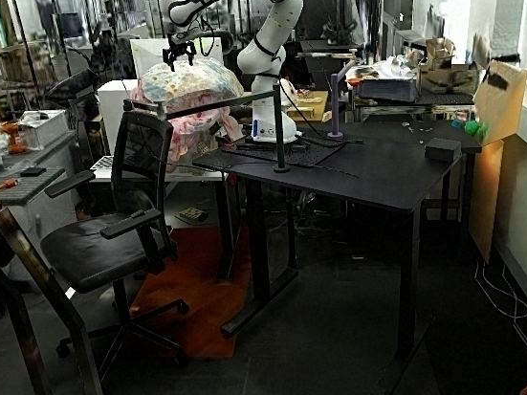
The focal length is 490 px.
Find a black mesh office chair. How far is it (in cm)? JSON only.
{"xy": [137, 196], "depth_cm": 229.6}
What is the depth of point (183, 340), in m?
2.401
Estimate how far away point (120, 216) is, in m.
2.388
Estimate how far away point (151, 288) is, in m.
2.805
